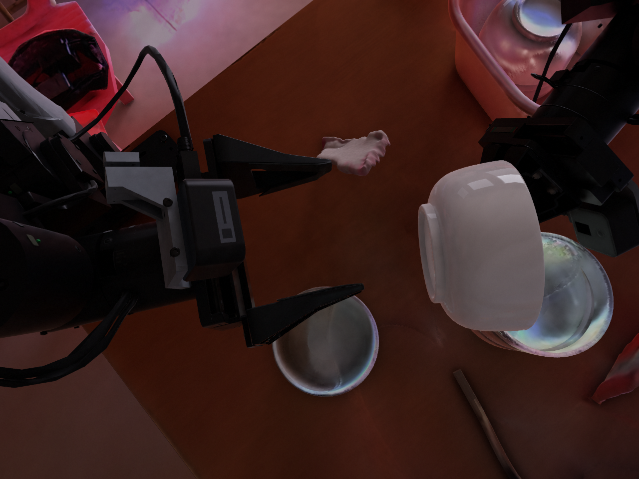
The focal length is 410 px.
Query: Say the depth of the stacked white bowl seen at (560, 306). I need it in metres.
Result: 0.411 meters
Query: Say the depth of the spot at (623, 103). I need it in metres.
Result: 0.289 meters
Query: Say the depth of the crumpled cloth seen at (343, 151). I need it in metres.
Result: 0.483 meters
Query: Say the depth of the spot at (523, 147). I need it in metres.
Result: 0.293 meters
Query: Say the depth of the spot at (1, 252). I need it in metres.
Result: 0.176 meters
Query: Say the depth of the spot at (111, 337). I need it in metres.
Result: 0.230 meters
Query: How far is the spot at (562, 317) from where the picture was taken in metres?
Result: 0.408 meters
